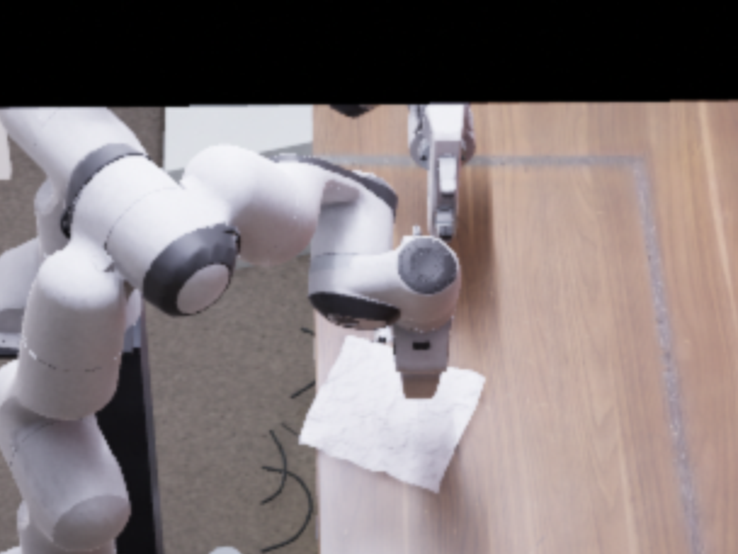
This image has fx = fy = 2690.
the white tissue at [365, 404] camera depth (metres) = 3.50
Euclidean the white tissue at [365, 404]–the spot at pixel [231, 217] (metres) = 0.70
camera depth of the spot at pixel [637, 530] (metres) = 3.38
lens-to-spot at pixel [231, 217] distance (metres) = 2.86
